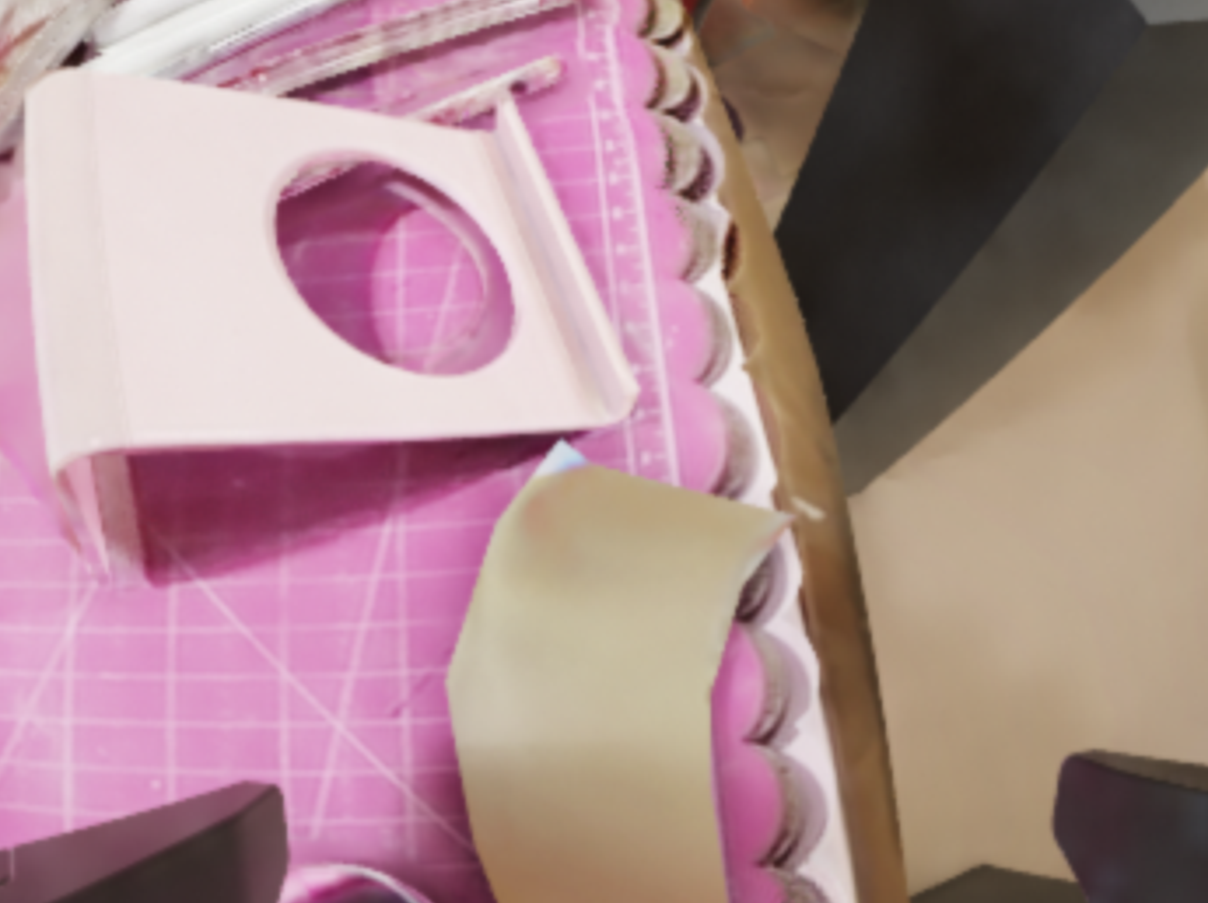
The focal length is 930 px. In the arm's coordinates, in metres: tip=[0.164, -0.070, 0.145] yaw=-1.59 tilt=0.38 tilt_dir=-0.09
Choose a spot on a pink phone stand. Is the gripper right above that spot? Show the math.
Pink phone stand: pixel (187, 288)
Where the gripper would land: (628, 800)
Error right in the picture ~ -0.075 m
Error up in the picture ~ 0.081 m
Picture right, in the arm's axes = (cos(yaw), sin(yaw)) = (cos(-1.59), sin(-1.59)) = (-0.019, -1.000)
Picture up, in the arm's axes = (-sin(yaw), cos(yaw)) = (1.000, -0.019)
Move = error right * picture right + error up * picture up = -0.075 * (-0.019, -1.000) + 0.081 * (1.000, -0.019) = (0.082, 0.073) m
New position = tip + move = (0.164, -0.070) + (0.082, 0.073) = (0.246, 0.003) m
Length of the move = sqrt(0.082**2 + 0.073**2) = 0.110 m
Lined up (within 0.02 m)? 0.110 >= 0.02, so no
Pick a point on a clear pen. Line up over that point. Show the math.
Clear pen: pixel (432, 29)
Where the gripper would land: (628, 800)
Error right in the picture ~ -0.044 m
Error up in the picture ~ 0.178 m
Picture right, in the arm's axes = (cos(yaw), sin(yaw)) = (cos(-1.59), sin(-1.59)) = (-0.019, -1.000)
Picture up, in the arm's axes = (-sin(yaw), cos(yaw)) = (1.000, -0.019)
Move = error right * picture right + error up * picture up = -0.044 * (-0.019, -1.000) + 0.178 * (1.000, -0.019) = (0.179, 0.041) m
New position = tip + move = (0.164, -0.070) + (0.179, 0.041) = (0.343, -0.029) m
Length of the move = sqrt(0.179**2 + 0.041**2) = 0.184 m
Lined up to begin with (within 0.02 m)? 0.184 >= 0.02, so no
